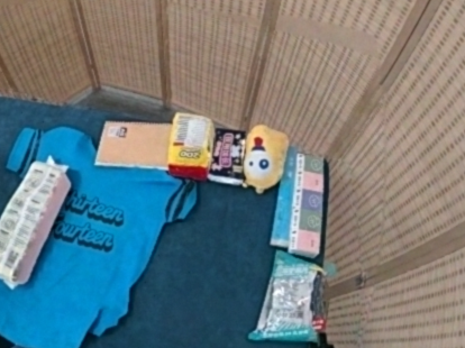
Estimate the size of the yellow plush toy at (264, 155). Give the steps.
Physical span ≈ 16.7 cm
Opposite edges: (257, 191), (270, 127)
Apparent span = √((270 - 257)² + (191 - 127)²) = 65 px
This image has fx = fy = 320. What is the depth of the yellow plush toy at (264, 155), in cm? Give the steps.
Depth = focal length × physical span / apparent span = 320 × 16.7 / 65 = 82.2 cm
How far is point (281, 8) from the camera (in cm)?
103.1
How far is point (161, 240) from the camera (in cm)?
77.3
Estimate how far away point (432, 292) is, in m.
0.651
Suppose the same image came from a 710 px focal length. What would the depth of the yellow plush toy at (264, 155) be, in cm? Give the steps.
Depth = focal length × physical span / apparent span = 710 × 16.7 / 65 = 182.4 cm
